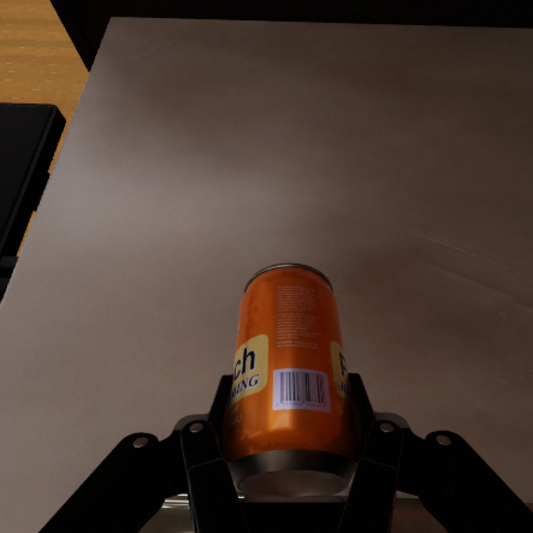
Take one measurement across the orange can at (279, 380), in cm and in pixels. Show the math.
True size ≈ 5.2 cm
Edges: (232, 380), (348, 380)
Apparent size = 348 - 232 = 116 px
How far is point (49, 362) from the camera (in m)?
0.275
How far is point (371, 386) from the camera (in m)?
0.270
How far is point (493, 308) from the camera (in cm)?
29.5
